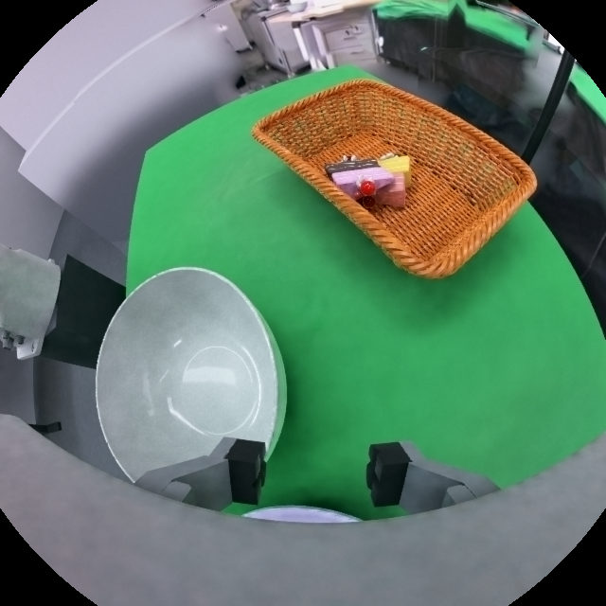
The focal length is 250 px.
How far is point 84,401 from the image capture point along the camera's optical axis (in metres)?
1.180

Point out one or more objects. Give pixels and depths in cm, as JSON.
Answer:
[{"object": "black stand", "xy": [532, 148], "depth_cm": 27.5}, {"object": "orange wicker basket", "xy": [414, 246], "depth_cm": 25.3}, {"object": "pink brown cake", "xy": [348, 180], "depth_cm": 24.2}]

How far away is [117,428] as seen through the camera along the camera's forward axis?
18.3 centimetres

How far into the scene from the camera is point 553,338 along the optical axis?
0.184 m

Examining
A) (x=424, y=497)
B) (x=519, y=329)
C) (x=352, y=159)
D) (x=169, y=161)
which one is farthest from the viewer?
(x=169, y=161)

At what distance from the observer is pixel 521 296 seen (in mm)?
210

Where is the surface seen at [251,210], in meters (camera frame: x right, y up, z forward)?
(-0.072, 0.129, 0.330)

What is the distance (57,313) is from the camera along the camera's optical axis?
250 millimetres

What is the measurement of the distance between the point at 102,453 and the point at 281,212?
1.777 meters

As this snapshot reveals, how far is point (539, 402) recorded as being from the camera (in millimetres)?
169

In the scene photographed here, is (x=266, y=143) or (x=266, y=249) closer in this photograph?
(x=266, y=143)

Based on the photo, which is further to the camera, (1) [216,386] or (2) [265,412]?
(1) [216,386]

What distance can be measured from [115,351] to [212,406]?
12.1 cm

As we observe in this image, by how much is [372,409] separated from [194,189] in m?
0.427

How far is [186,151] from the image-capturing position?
452 mm

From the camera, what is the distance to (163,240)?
1.174 ft

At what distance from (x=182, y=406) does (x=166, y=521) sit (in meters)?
0.261

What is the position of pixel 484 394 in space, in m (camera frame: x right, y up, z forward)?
(0.180, -0.090, 0.193)
